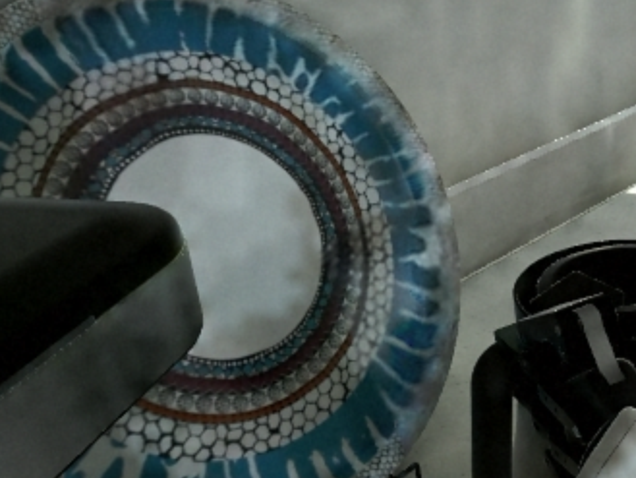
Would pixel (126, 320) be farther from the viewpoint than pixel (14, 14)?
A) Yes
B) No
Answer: B) No
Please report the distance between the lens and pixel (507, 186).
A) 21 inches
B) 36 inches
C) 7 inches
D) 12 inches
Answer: B) 36 inches
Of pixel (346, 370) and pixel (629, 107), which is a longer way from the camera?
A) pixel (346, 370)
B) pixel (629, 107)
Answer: B) pixel (629, 107)
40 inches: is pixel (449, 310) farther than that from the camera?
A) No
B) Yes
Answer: A) No
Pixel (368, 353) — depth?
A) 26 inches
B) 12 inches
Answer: A) 26 inches
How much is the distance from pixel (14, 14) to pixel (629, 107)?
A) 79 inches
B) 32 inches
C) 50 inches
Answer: B) 32 inches
